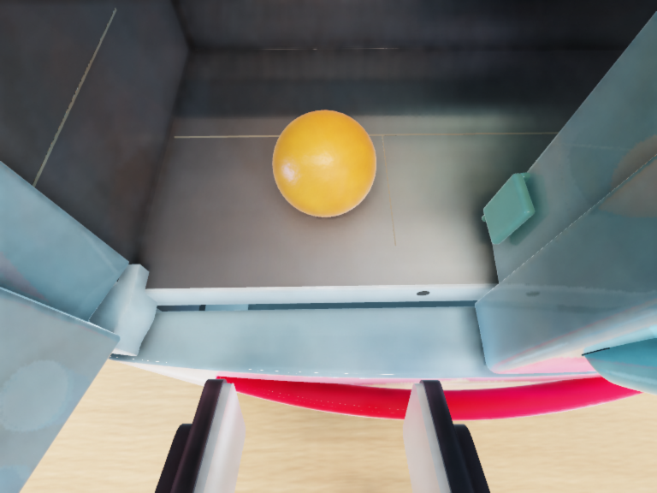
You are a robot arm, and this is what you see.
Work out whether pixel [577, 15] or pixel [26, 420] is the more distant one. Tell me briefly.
That's pixel [577, 15].
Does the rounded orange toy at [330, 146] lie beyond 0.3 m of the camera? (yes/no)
no
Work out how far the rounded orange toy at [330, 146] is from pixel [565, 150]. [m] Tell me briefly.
About 0.083 m apart.
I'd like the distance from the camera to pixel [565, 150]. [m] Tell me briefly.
0.114 m or so.
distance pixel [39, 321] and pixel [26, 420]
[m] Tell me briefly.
I get 0.037 m.
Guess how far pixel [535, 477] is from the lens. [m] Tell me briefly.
Close to 0.310 m.
